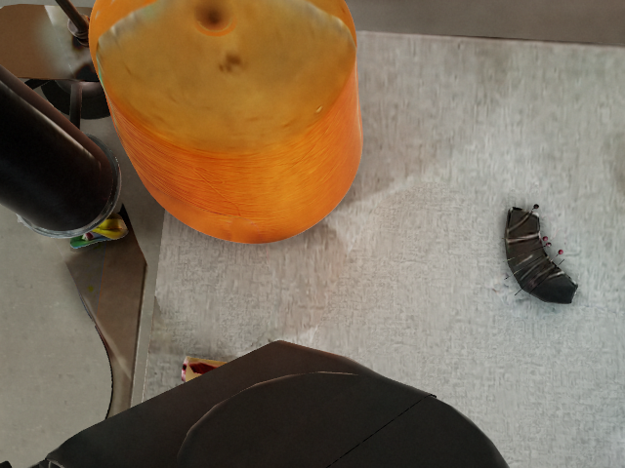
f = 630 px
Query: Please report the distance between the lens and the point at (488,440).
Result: 0.140 metres
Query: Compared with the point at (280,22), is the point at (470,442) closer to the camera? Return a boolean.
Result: true
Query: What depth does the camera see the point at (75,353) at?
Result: 0.467 metres
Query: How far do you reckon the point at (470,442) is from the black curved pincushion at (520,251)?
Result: 0.336 metres
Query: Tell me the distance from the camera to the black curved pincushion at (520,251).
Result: 0.452 metres
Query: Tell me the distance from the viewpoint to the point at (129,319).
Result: 0.472 metres
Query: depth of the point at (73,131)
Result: 0.391 metres
